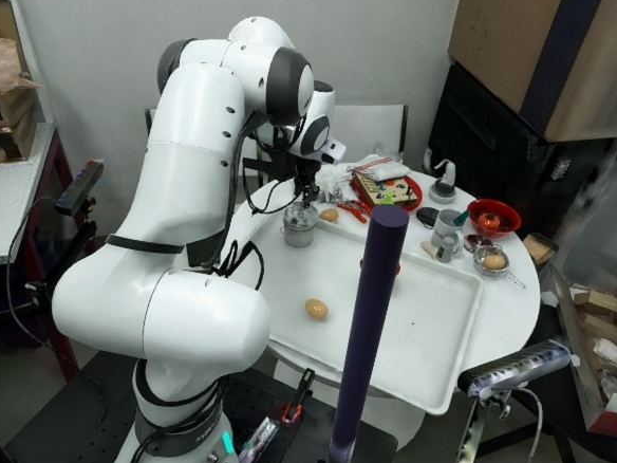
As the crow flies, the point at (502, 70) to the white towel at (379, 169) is 0.63 m.
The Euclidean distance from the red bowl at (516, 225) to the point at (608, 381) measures 0.49 m.
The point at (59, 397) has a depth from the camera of 0.88 m.
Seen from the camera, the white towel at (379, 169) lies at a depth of 1.52 m.
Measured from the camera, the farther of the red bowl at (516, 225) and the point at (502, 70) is the point at (502, 70).
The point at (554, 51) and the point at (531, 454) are 1.27 m apart.
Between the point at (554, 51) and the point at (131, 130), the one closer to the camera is the point at (554, 51).
